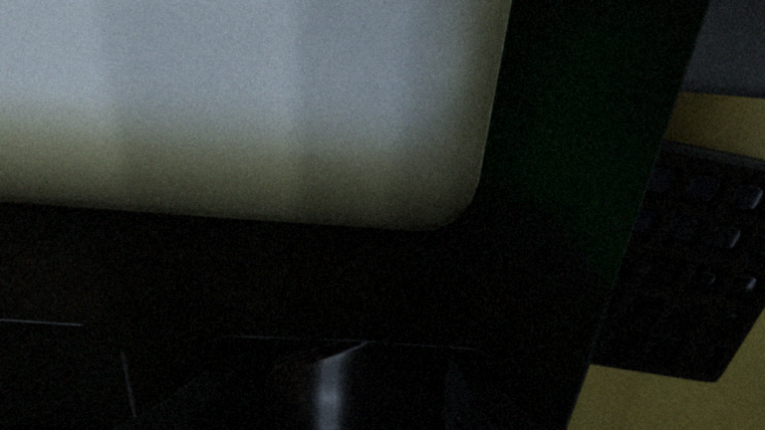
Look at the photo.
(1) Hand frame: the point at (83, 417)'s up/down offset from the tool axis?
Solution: Down: 3.1 centimeters
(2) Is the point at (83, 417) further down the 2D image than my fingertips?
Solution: Yes
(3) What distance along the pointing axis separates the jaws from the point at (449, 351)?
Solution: 1.2 centimeters
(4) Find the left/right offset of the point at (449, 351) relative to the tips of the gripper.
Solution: Right: 2.5 centimeters
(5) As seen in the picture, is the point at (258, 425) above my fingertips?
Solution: No
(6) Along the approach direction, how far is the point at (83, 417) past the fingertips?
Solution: 1.4 centimeters
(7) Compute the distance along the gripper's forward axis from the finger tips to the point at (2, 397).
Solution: 1.3 centimeters
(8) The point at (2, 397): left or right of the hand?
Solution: Left
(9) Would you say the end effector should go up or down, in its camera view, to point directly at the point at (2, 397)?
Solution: Down
